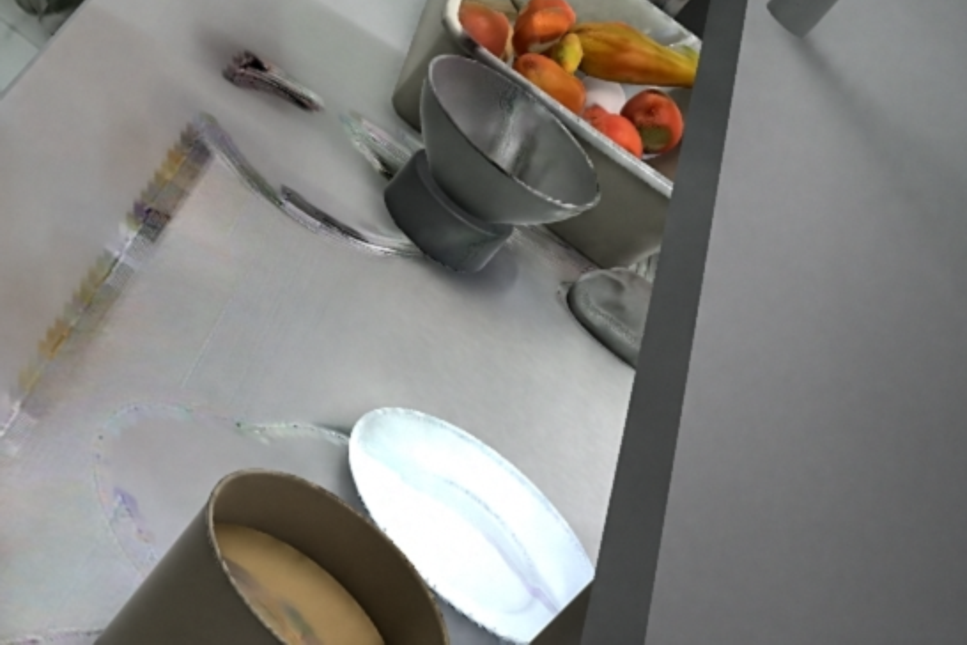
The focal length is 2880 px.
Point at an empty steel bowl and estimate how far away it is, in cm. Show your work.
Location: (493, 169)
Endpoints: (424, 79), (563, 219)
Apparent size = sqrt((563 - 424)^2 + (219 - 79)^2) = 197 px
Physical size ≈ 14.0 cm
Distance = focal length * physical size / apparent size = 2880 * 14.0 / 197 = 204.7 cm
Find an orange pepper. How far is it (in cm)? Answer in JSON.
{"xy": [553, 16], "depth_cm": 237.5}
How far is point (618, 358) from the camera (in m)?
2.14
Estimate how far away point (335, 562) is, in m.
1.48
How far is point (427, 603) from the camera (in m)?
1.45
